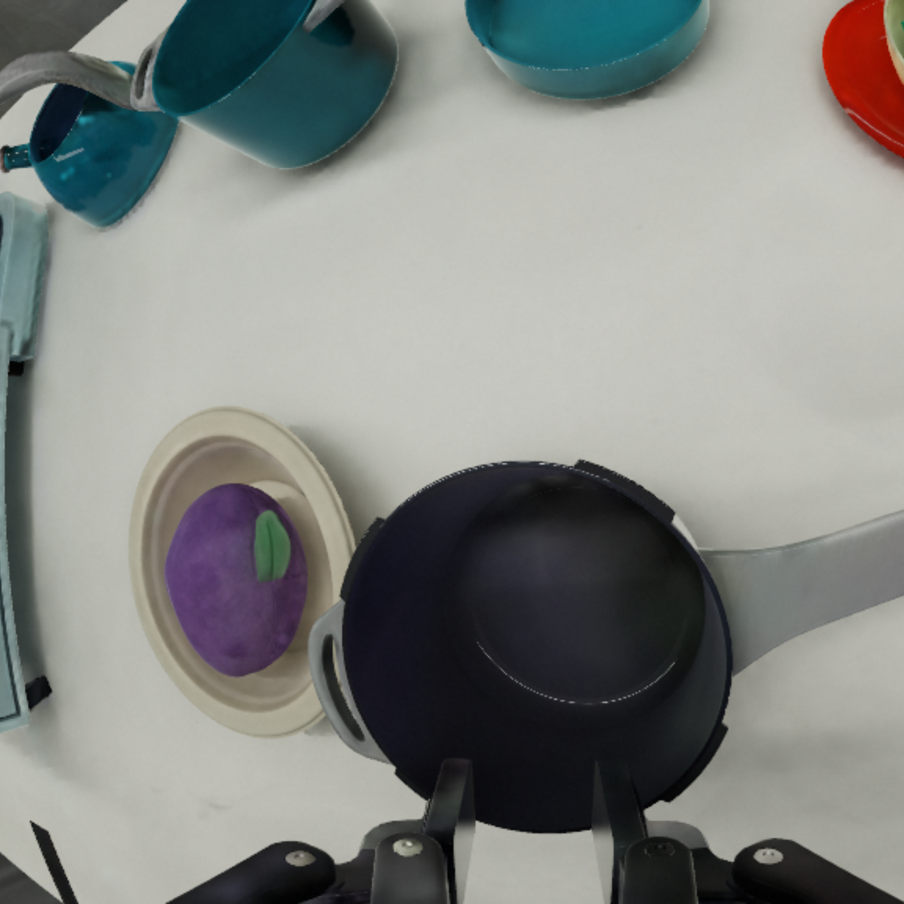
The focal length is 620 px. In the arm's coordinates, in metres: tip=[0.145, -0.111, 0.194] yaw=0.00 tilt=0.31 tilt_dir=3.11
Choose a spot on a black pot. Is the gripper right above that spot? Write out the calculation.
Black pot: pixel (515, 652)
Where the gripper would land: (613, 665)
Gap right in the picture ≈ -0.042 m
Gap up in the picture ≈ 0.003 m
Picture right, in the arm's axes = (cos(yaw), sin(yaw)) = (cos(0.00), sin(0.00)) = (1.000, 0.000)
Picture up, in the arm's axes = (-sin(yaw), cos(yaw)) = (0.000, 1.000)
Move = gap right * picture right + gap up * picture up = -0.042 * (1.000, 0.000) + 0.003 * (0.000, 1.000) = (-0.042, 0.003) m
Target = tip + move = (0.145, -0.111) + (-0.042, 0.003) = (0.103, -0.108) m
Length of the move = sqrt((-0.042)^2 + 0.003^2) = 0.042 m
Lined up (within 0.02 m)? 0.042 >= 0.02, so no
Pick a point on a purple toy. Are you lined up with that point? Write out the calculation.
Purple toy: pixel (225, 611)
Where the gripper would land: (613, 665)
Gap right in the picture ≈ -0.152 m
Gap up in the picture ≈ 0.020 m
Picture right, in the arm's axes = (cos(yaw), sin(yaw)) = (cos(0.00), sin(0.00)) = (1.000, 0.000)
Picture up, in the arm's axes = (-sin(yaw), cos(yaw)) = (0.000, 1.000)
Move = gap right * picture right + gap up * picture up = -0.152 * (1.000, 0.000) + 0.020 * (0.000, 1.000) = (-0.152, 0.020) m
Target = tip + move = (0.145, -0.111) + (-0.152, 0.020) = (-0.007, -0.091) m
Length of the move = sqrt((-0.152)^2 + 0.020^2) = 0.153 m
Lined up (within 0.02 m)? 0.153 >= 0.02, so no
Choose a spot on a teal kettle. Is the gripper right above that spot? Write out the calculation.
Teal kettle: pixel (90, 157)
Where the gripper would land: (613, 665)
Gap right in the picture ≈ -0.318 m
Gap up in the picture ≈ 0.277 m
Picture right, in the arm's axes = (cos(yaw), sin(yaw)) = (cos(0.00), sin(0.00)) = (1.000, 0.000)
Picture up, in the arm's axes = (-sin(yaw), cos(yaw)) = (0.000, 1.000)
Move = gap right * picture right + gap up * picture up = -0.318 * (1.000, 0.000) + 0.277 * (0.000, 1.000) = (-0.318, 0.277) m
Target = tip + move = (0.145, -0.111) + (-0.318, 0.277) = (-0.173, 0.166) m
Length of the move = sqrt((-0.318)^2 + 0.277^2) = 0.422 m
Lined up (within 0.02 m)? 0.422 >= 0.02, so no
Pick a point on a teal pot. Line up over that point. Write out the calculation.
Teal pot: pixel (342, 69)
Where the gripper would land: (613, 665)
Gap right in the picture ≈ -0.114 m
Gap up in the picture ≈ 0.263 m
Picture right, in the arm's axes = (cos(yaw), sin(yaw)) = (cos(0.00), sin(0.00)) = (1.000, 0.000)
Picture up, in the arm's axes = (-sin(yaw), cos(yaw)) = (0.000, 1.000)
Move = gap right * picture right + gap up * picture up = -0.114 * (1.000, 0.000) + 0.263 * (0.000, 1.000) = (-0.114, 0.263) m
Target = tip + move = (0.145, -0.111) + (-0.114, 0.263) = (0.031, 0.152) m
Length of the move = sqrt((-0.114)^2 + 0.263^2) = 0.287 m
Lined up before moving (within 0.02 m)? 0.287 >= 0.02, so no
